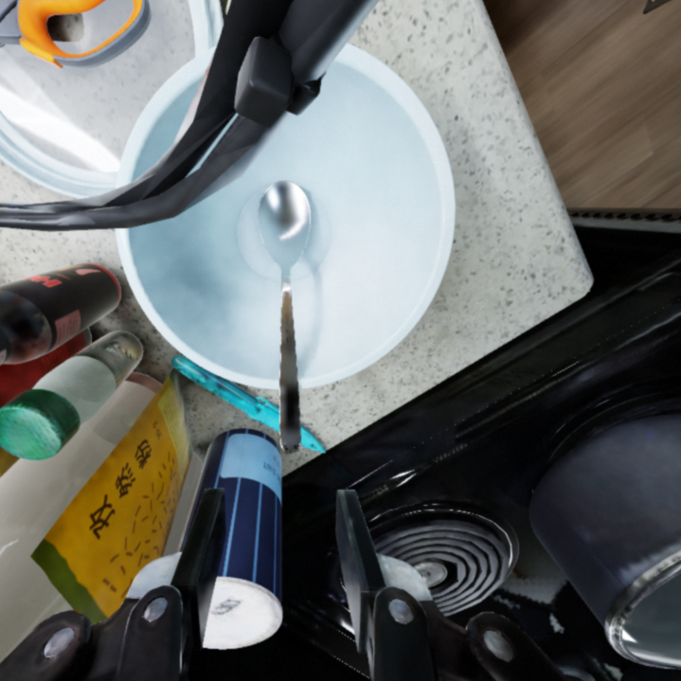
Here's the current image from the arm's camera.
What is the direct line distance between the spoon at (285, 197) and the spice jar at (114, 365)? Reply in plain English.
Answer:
0.185 metres or so.
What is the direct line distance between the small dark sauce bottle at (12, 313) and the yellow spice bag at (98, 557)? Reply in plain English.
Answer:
0.143 metres or so.
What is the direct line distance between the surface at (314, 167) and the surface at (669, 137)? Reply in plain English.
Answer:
1.540 metres or so.
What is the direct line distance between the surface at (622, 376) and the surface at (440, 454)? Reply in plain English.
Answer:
0.159 metres or so.
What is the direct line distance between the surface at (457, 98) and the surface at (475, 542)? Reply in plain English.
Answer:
0.407 metres or so.
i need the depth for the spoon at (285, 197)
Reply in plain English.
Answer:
The camera is 0.210 metres from the spoon at (285, 197).
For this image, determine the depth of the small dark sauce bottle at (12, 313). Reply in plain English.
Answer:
I'd say 0.118 metres.
